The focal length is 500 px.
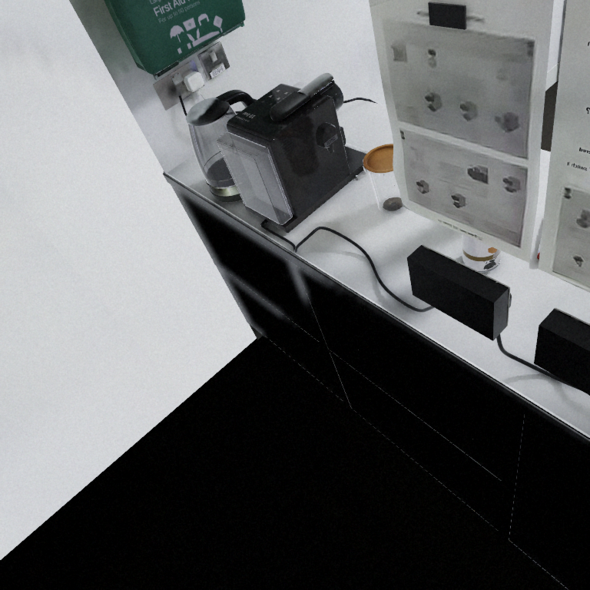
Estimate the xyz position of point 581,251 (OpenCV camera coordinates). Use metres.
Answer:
(0.297, -0.045, 0.524)

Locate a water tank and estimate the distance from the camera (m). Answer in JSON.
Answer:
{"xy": [241, 156], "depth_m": 1.118}

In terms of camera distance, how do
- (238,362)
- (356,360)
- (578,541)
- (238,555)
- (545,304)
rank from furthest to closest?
(238,362)
(238,555)
(356,360)
(578,541)
(545,304)

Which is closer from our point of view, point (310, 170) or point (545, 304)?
point (545, 304)

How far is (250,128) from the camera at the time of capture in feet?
3.69

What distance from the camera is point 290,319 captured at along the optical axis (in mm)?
1584

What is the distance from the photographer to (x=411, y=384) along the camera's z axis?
1149 mm

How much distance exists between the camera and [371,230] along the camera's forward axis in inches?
45.54

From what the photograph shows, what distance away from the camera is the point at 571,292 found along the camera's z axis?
90.9cm

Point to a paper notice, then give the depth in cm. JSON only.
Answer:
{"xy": [470, 80], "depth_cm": 49.0}

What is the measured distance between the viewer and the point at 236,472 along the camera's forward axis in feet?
6.04

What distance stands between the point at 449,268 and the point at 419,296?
9.3 cm

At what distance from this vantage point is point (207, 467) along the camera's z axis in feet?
6.20

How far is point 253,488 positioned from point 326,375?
0.50 metres

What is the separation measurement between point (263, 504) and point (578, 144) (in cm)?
159.0

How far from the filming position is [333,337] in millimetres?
1363

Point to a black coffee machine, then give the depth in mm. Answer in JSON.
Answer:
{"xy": [303, 162], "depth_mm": 1157}

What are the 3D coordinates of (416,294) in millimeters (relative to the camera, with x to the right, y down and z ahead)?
(189, -1, 784)

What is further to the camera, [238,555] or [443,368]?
[238,555]

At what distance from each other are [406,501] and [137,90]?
1.48m
